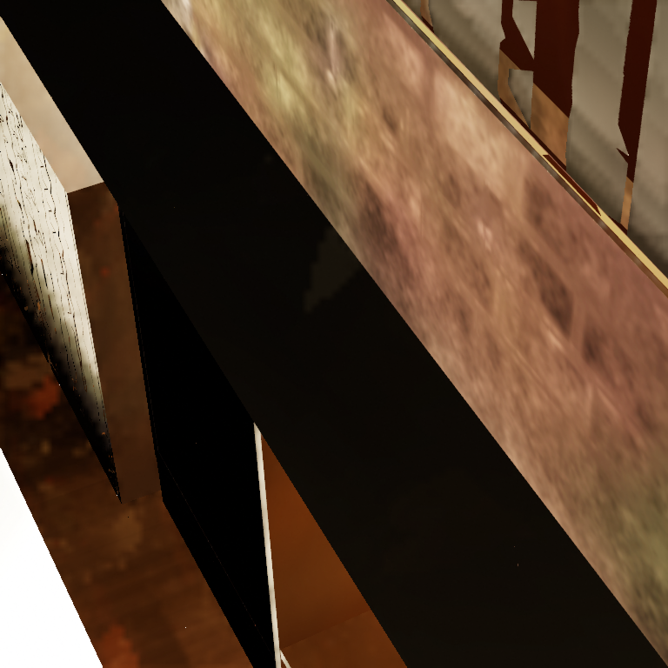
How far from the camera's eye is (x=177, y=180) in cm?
124.9

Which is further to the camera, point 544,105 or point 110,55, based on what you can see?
point 110,55

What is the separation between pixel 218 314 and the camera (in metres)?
1.143

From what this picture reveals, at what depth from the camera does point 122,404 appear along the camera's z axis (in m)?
2.406

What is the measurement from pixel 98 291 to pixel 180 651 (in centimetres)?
52.6

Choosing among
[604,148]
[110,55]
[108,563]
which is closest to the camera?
[604,148]

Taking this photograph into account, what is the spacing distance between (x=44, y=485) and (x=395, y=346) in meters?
1.557

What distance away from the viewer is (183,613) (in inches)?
94.35

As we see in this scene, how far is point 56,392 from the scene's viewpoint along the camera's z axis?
2720 mm

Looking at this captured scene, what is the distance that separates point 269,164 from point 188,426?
980mm

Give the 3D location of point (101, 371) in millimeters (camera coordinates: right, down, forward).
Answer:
(-328, 53, 2346)

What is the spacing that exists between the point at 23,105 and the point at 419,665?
4.874ft

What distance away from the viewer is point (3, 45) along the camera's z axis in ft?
7.732

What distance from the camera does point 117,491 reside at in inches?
100.96

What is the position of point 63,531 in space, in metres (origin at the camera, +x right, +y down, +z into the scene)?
(-0.409, 0.299, 2.510)

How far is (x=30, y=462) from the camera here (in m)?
2.612

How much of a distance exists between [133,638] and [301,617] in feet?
2.010

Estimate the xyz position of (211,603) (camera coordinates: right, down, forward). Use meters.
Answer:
(-0.177, 0.390, 2.408)

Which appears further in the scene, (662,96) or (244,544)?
(244,544)

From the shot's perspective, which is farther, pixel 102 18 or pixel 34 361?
pixel 34 361

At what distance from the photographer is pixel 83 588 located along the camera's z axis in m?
2.433

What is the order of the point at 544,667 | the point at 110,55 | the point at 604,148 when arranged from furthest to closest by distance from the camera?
the point at 110,55 → the point at 544,667 → the point at 604,148

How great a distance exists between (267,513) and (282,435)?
2.043 ft
